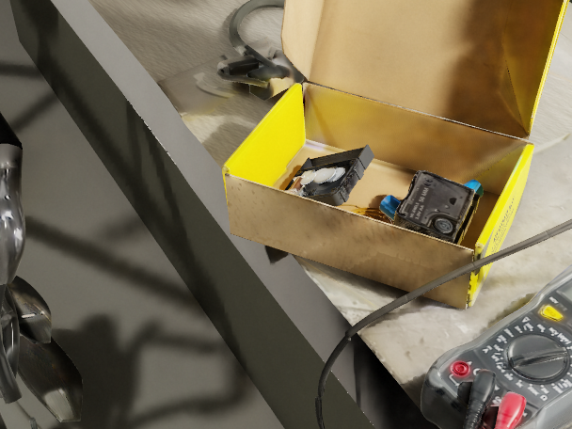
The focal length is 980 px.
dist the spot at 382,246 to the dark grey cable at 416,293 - 4.4 centimetres
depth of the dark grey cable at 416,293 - 60.1 centimetres
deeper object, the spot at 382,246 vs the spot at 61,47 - the spot at 61,47
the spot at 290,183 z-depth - 71.0 centimetres
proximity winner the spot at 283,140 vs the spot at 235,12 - the spot at 283,140
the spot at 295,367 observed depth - 110.1 centimetres
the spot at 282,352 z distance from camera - 112.4 centimetres
